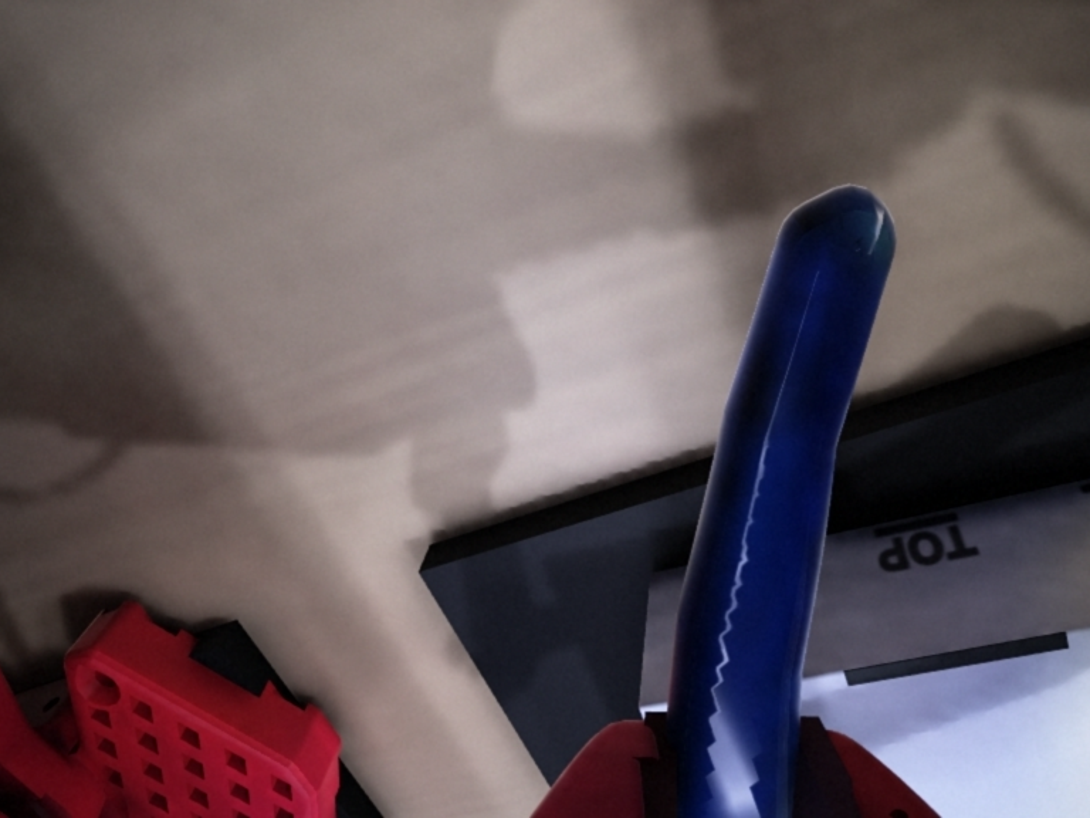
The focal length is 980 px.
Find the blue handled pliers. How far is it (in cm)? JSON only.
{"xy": [748, 574], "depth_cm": 8.9}
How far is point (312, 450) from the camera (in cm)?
18.7
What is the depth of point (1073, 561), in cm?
14.4
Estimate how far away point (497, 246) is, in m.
0.163
